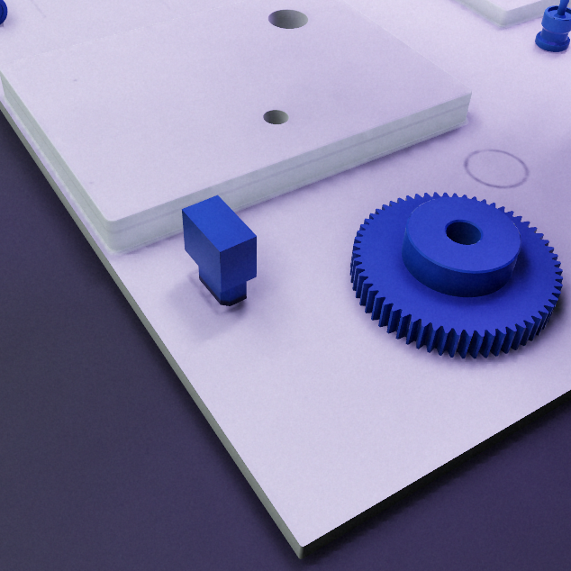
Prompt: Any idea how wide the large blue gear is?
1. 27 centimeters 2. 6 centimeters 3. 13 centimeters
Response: 2

